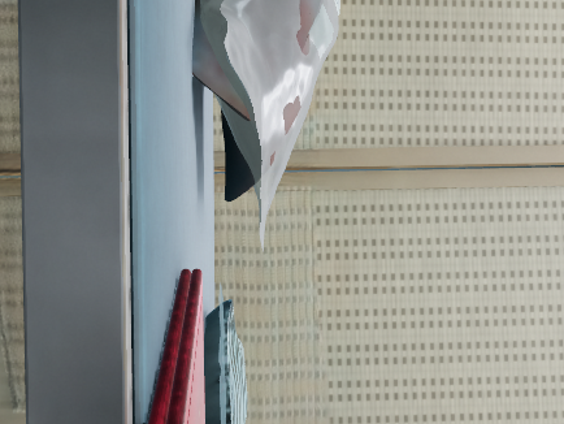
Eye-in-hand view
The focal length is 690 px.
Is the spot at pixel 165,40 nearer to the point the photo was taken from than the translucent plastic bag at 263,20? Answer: yes
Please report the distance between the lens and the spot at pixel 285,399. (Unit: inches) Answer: 45.5 in
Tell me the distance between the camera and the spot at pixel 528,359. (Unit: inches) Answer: 47.0 in
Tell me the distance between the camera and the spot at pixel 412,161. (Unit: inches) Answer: 46.9 in
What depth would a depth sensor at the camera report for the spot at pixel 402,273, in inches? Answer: 46.9 in
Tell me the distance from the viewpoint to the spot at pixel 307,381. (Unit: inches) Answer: 45.7 in
